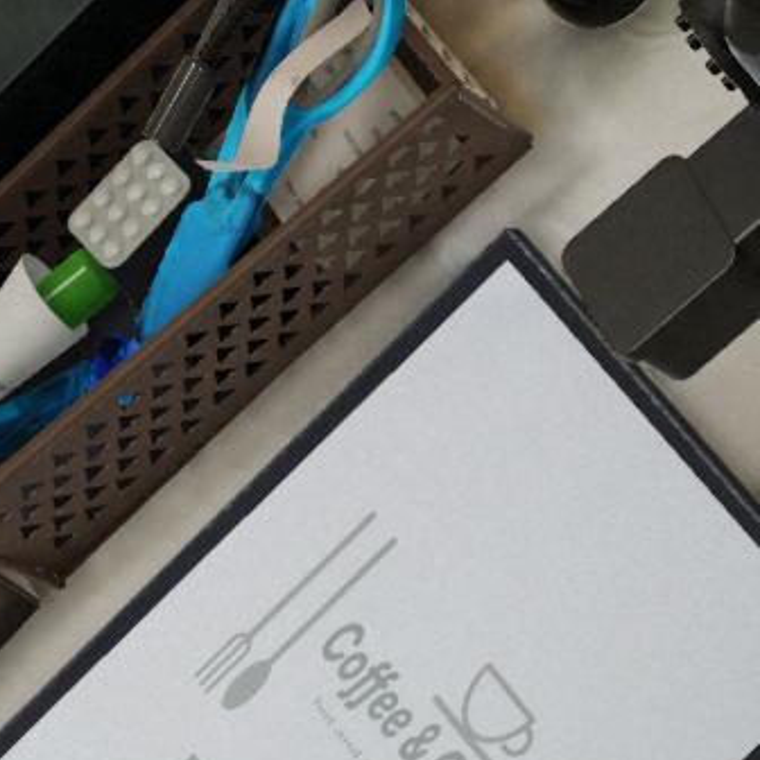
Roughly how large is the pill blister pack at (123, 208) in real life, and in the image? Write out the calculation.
True size ≈ 4.4 cm
Edges: (86, 247), (172, 160)
Size in pixels = √((172 − 86)² + (247 − 160)²) = 122 px
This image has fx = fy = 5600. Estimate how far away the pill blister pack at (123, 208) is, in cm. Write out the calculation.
Distance from the camera = focal length × true size ÷ size in pixels = 5600 × 4.4 ÷ 122 = 202.0 cm
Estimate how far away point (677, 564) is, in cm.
184.1
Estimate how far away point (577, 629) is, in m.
1.854
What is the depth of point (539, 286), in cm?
192.5
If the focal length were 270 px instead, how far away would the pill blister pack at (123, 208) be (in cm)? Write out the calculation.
Distance from the camera = focal length × true size ÷ size in pixels = 270 × 4.4 ÷ 122 = 9.7 cm
